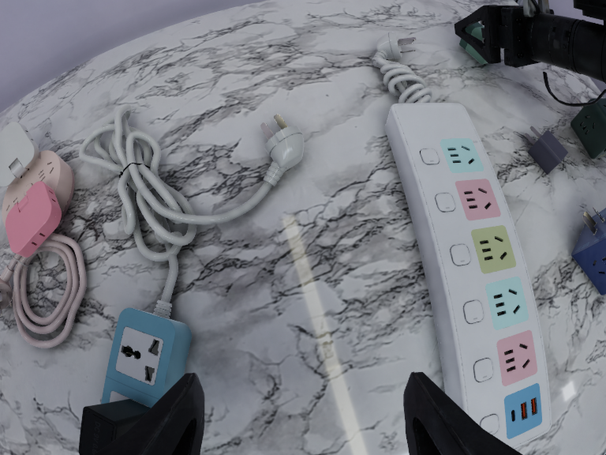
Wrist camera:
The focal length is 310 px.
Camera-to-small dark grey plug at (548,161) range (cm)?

about 25.0 cm

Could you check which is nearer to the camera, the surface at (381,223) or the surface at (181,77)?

the surface at (381,223)

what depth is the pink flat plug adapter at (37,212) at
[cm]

about 21.5 cm

